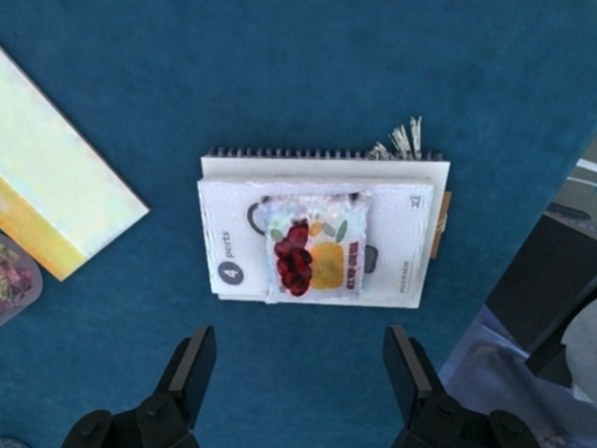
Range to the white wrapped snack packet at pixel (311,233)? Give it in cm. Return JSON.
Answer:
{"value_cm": 22.5}
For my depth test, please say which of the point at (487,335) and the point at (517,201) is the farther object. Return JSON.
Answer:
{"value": "point at (487,335)"}
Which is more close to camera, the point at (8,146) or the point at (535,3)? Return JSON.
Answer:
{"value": "point at (535,3)"}
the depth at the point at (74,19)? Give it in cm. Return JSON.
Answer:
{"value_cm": 22.9}
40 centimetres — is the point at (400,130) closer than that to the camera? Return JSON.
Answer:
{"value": true}
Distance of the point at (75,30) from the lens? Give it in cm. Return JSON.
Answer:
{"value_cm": 23.2}
